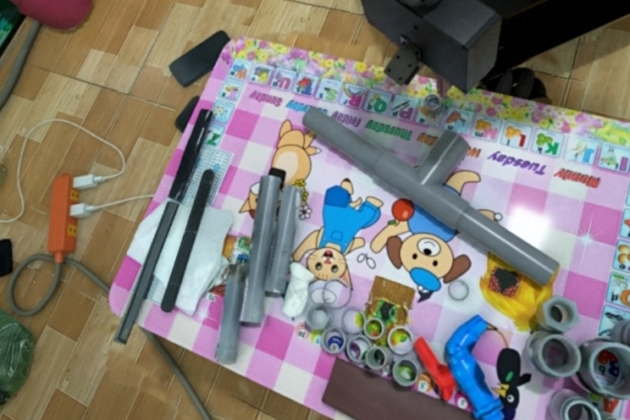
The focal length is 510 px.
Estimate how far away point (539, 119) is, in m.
0.649
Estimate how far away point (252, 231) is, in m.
0.661
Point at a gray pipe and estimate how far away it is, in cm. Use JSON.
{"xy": [293, 201], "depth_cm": 66.1}
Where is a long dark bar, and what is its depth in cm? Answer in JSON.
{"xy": [123, 339], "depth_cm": 66.5}
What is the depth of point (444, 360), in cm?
58.0
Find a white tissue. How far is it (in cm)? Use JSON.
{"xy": [211, 225], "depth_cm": 70.0}
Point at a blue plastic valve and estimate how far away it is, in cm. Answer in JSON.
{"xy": [461, 376], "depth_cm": 54.3}
